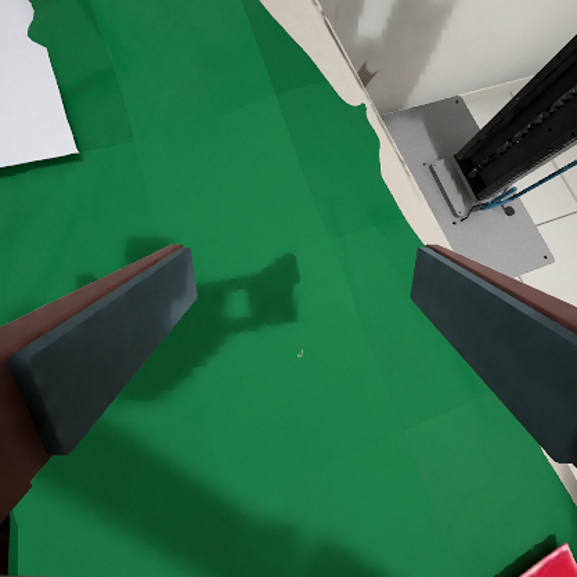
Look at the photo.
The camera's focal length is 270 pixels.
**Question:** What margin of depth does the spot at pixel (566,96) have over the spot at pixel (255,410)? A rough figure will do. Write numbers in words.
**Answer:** twenty-two centimetres

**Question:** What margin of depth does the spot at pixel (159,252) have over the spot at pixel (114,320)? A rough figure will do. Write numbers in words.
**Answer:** three centimetres

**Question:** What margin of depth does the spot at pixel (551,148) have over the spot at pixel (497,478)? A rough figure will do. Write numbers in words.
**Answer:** twenty-seven centimetres

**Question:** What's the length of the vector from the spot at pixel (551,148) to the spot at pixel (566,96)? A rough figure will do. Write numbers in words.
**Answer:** eight centimetres

